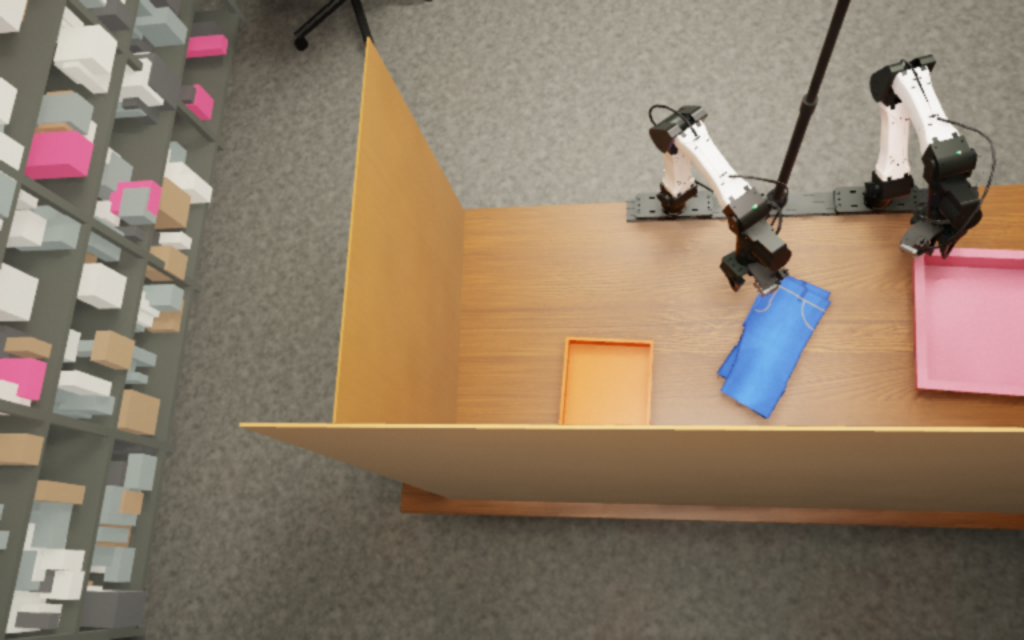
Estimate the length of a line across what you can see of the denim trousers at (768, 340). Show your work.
Physical span ≈ 15.4 cm
Endpoints: (742, 326), (799, 356)
Span in pixels = sqrt((799 - 742)^2 + (356 - 326)^2) = 64 px
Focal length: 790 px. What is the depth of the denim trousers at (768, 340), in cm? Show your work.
Depth = focal length * physical span / span in pixels = 790 * 15.4 / 64 = 190.1 cm
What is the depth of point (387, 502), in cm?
277.9
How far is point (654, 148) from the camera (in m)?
3.006
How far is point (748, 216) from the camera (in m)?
1.621
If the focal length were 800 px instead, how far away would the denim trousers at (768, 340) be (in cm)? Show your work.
Depth = focal length * physical span / span in pixels = 800 * 15.4 / 64 = 192.5 cm
